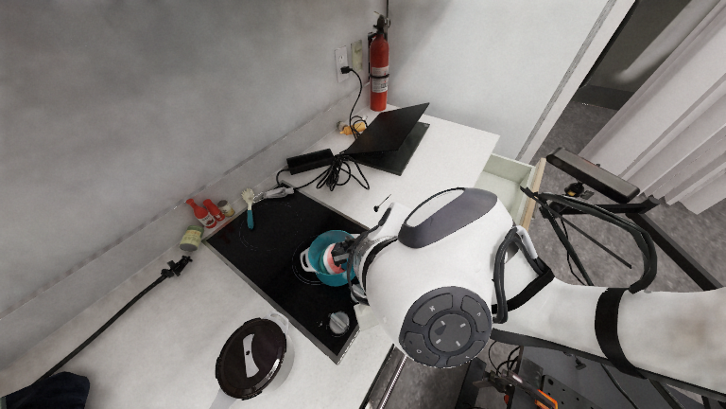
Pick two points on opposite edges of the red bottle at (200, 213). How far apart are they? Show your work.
Actual span ≈ 10.9 cm
Edges: (187, 199), (214, 227)
Span in the image = sqrt((214 - 187)^2 + (227 - 199)^2) = 39 px
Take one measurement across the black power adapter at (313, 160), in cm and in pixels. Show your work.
Actual span ≈ 16.6 cm
Edges: (288, 167), (333, 155)
Span in the image = sqrt((333 - 288)^2 + (167 - 155)^2) = 47 px
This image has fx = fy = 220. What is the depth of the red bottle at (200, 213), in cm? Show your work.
Distance from the camera = focal length * actual span / span in the image = 220 * 10.9 / 39 = 61.5 cm
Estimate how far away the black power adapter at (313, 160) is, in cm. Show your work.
Distance from the camera = focal length * actual span / span in the image = 220 * 16.6 / 47 = 77.7 cm
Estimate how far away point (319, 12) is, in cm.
70.1
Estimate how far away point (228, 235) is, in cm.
63.1
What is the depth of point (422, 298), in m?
0.16
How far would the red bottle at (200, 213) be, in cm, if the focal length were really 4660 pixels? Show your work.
Distance from the camera = focal length * actual span / span in the image = 4660 * 10.9 / 39 = 1302.4 cm
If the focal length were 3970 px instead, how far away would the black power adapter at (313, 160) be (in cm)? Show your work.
Distance from the camera = focal length * actual span / span in the image = 3970 * 16.6 / 47 = 1402.2 cm
